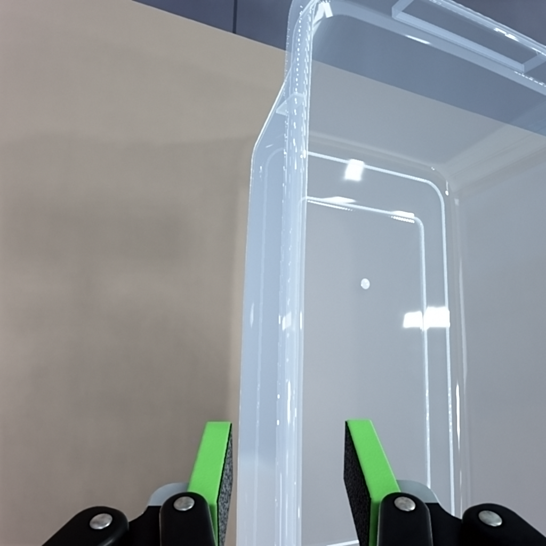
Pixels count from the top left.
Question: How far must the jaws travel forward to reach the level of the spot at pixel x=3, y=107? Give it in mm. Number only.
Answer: 80

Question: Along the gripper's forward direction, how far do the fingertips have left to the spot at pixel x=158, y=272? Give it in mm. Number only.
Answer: 88

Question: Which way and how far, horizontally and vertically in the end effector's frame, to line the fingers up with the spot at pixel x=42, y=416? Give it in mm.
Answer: 108 left, then 11 down

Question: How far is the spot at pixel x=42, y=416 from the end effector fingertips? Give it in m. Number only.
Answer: 0.118

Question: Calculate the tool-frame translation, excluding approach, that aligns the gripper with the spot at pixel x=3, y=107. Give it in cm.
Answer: 13.1 left, then 12.6 up

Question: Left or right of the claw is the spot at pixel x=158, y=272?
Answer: left

